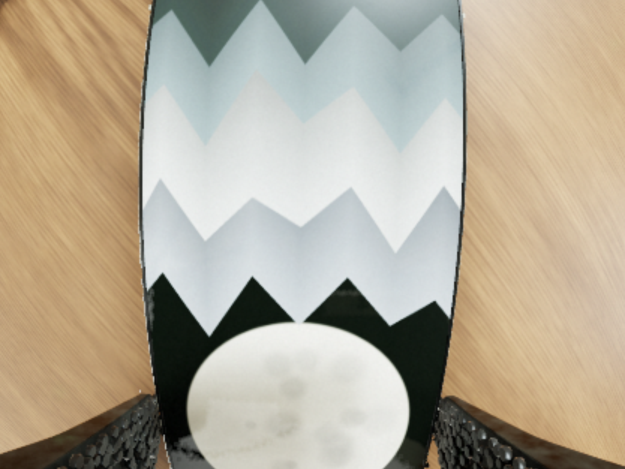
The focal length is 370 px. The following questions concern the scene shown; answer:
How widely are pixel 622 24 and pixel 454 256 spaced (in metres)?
0.13

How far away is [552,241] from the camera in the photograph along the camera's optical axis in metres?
0.10

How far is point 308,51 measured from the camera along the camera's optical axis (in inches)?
2.81

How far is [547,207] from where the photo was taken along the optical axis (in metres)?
0.10

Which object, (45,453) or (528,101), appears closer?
(45,453)

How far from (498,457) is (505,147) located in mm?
85

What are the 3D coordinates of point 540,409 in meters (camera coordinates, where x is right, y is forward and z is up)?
(0.084, 0.109, -0.063)

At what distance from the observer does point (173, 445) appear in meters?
0.08

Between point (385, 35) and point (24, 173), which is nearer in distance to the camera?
point (385, 35)

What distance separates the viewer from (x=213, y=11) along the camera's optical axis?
2.74 inches

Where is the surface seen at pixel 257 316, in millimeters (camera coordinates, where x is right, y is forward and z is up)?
(-12, 78, -18)

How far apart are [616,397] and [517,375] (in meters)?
0.06

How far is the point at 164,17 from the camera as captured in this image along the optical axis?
0.07 meters

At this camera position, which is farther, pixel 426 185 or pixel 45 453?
pixel 426 185

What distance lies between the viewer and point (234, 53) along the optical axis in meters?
0.07

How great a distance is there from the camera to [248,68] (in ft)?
0.23

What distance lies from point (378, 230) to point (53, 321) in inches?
4.27
